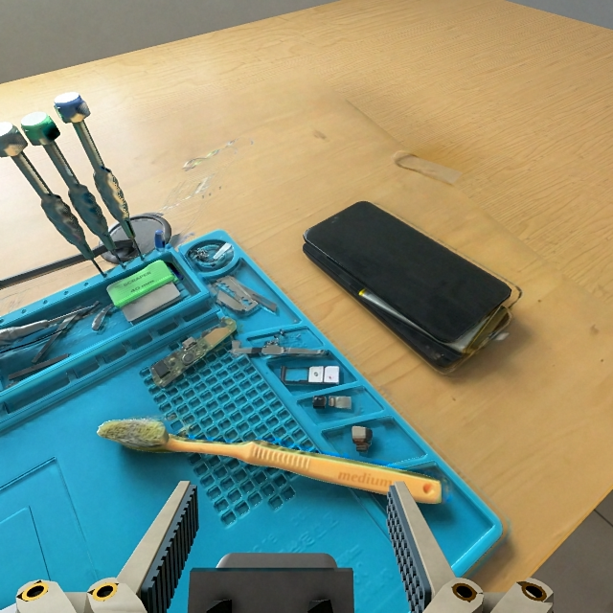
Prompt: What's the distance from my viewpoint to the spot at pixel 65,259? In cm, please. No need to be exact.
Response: From the lens, the spot at pixel 65,259 is about 35cm away.

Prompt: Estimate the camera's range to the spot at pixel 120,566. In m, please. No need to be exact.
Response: The spot at pixel 120,566 is at a depth of 0.22m.

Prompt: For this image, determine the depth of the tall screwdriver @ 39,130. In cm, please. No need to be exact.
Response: The tall screwdriver @ 39,130 has a depth from the camera of 24cm.

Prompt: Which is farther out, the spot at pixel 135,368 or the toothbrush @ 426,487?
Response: Ranking the spot at pixel 135,368 and the toothbrush @ 426,487 by depth, the farther comes out as the spot at pixel 135,368.

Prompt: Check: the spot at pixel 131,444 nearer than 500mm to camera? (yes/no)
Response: yes

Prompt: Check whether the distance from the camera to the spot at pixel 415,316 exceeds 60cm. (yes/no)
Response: no

